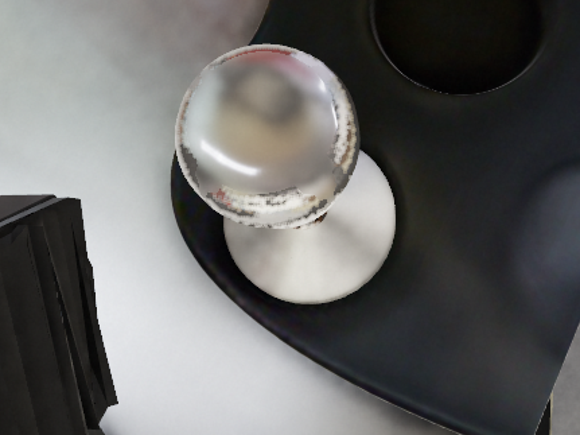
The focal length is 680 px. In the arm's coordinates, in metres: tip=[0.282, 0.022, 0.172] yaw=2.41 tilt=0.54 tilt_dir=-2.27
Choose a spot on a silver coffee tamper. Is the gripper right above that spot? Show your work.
Silver coffee tamper: at (264, 150)
Where the gripper would land: (396, 366)
Offset right in the picture ≈ -0.027 m
Offset up in the picture ≈ 0.043 m
Picture right, in the arm's axes = (cos(yaw), sin(yaw)) = (cos(2.41), sin(2.41)) = (-0.744, 0.668)
Picture up, in the arm's axes = (-sin(yaw), cos(yaw)) = (-0.668, -0.744)
Move = offset right · picture right + offset up · picture up = -0.027 · (-0.744, 0.668) + 0.043 · (-0.668, -0.744) = (-0.009, -0.050) m
New position = tip + move = (0.282, 0.022) + (-0.009, -0.050) = (0.273, -0.028) m
Distance to move = √((-0.009)² + (-0.050)²) = 0.051 m
Lined up (within 0.02 m)? 0.051 ≥ 0.02, so no
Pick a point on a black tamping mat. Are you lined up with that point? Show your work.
Black tamping mat: at (514, 42)
Where the gripper would land: (396, 366)
Offset right in the picture ≈ 0.044 m
Offset up in the picture ≈ 0.114 m
Picture right, in the arm's axes = (cos(yaw), sin(yaw)) = (cos(2.41), sin(2.41)) = (-0.744, 0.668)
Picture up, in the arm's axes = (-sin(yaw), cos(yaw)) = (-0.668, -0.744)
Move = offset right · picture right + offset up · picture up = 0.044 · (-0.744, 0.668) + 0.114 · (-0.668, -0.744) = (-0.109, -0.055) m
New position = tip + move = (0.282, 0.022) + (-0.109, -0.055) = (0.173, -0.033) m
Distance to move = √((-0.109)² + (-0.055)²) = 0.122 m
Lined up (within 0.02 m)? 0.122 ≥ 0.02, so no
